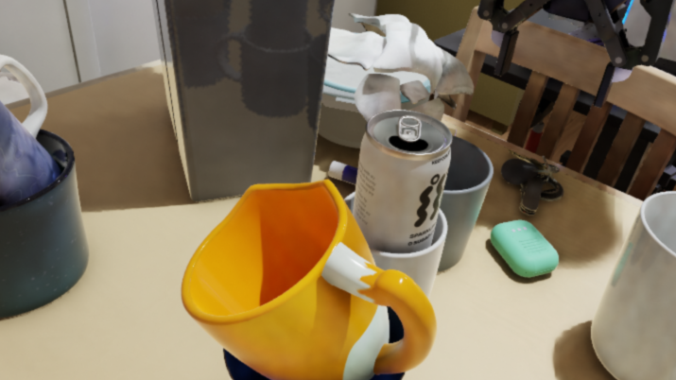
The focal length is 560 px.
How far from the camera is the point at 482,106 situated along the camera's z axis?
7.238ft

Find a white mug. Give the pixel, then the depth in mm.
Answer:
[658,350], 348 mm

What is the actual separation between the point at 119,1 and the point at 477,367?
1.677 m

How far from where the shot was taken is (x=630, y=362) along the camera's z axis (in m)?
0.368

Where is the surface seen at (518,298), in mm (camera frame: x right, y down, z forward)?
(148, 88, 449)

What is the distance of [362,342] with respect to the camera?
26.7 centimetres

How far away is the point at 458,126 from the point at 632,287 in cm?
35.5

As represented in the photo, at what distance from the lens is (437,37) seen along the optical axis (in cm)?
221.1

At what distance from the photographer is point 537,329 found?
424mm

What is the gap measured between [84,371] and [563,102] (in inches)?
23.72

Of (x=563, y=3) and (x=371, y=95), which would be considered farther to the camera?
(x=371, y=95)

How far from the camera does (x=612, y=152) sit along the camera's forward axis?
670 millimetres

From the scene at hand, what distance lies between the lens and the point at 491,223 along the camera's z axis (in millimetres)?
524

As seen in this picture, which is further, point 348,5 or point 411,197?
point 348,5

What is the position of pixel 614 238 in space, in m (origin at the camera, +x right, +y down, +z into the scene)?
(0.266, 0.047, 0.519)

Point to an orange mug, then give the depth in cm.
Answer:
(262, 275), 31.5 cm

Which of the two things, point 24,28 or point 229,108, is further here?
point 24,28

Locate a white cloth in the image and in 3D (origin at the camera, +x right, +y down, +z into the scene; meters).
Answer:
(403, 37), at (0.063, -0.146, 0.529)

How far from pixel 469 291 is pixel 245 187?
22.1cm

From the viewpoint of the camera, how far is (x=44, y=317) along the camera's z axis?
1.339 ft
